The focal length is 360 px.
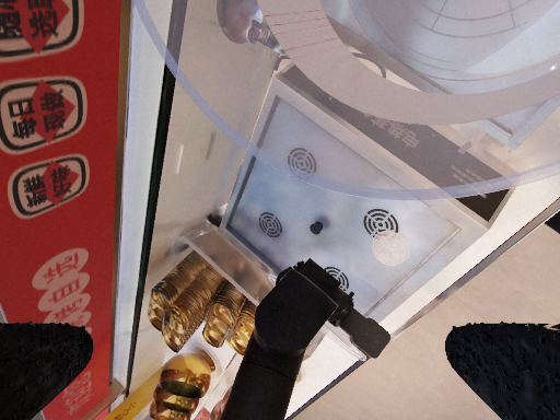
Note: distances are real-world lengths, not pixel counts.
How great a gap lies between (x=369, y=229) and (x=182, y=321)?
50.6cm

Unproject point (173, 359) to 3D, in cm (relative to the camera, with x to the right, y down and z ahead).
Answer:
(-44.0, 61.7, 147.7)

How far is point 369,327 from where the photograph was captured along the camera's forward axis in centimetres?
55.6

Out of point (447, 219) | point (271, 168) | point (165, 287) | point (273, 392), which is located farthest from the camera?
point (165, 287)

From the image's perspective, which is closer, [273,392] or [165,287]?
[273,392]

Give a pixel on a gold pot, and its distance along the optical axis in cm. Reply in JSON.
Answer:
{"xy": [191, 368], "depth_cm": 143.9}

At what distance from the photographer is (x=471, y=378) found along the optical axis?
8.4 cm

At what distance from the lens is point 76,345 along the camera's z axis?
88 mm

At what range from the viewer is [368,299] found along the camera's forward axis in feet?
2.711

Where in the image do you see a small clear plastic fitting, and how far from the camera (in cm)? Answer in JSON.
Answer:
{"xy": [394, 255], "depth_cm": 70.2}

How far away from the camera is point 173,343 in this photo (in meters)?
1.010

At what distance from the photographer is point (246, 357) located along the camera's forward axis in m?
0.457

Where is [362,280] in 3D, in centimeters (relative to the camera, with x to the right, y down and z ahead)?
(18.7, 16.0, 81.1)

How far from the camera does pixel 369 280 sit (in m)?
0.800

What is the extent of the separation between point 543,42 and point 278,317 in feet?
1.291

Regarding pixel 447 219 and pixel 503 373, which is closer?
pixel 503 373

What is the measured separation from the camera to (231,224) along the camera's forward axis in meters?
0.997

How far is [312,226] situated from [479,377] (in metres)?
0.719

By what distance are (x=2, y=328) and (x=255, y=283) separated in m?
0.946
